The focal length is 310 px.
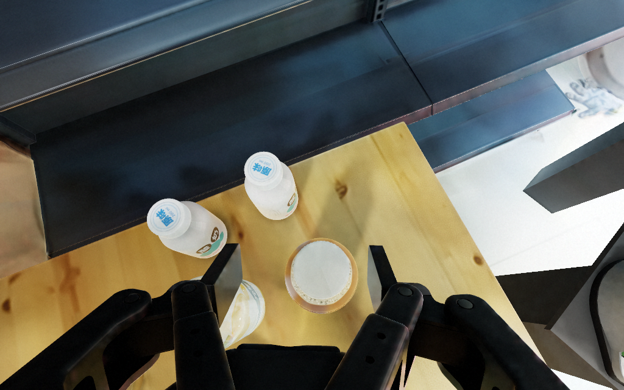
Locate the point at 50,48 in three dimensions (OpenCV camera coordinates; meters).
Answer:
(-0.232, -0.130, 0.277)

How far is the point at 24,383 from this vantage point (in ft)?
0.25

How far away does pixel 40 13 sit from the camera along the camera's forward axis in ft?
0.95

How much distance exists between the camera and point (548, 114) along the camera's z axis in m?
1.14

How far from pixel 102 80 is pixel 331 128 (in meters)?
0.51

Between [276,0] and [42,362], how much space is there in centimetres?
33.2

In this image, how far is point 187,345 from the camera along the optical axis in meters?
0.08

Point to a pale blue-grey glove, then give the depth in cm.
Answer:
(592, 93), 131.4 cm

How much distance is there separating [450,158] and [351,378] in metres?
1.15

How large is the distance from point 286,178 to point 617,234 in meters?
0.45

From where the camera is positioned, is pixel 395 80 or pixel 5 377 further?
pixel 395 80

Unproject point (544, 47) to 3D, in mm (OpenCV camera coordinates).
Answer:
(566, -360, 761)

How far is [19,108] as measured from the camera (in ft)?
2.17

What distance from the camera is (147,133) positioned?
72.6 cm

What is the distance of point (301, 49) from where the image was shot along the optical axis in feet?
2.58

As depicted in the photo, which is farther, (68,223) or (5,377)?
(68,223)

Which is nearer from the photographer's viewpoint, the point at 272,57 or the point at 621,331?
the point at 621,331

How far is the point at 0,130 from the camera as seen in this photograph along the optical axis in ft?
2.18
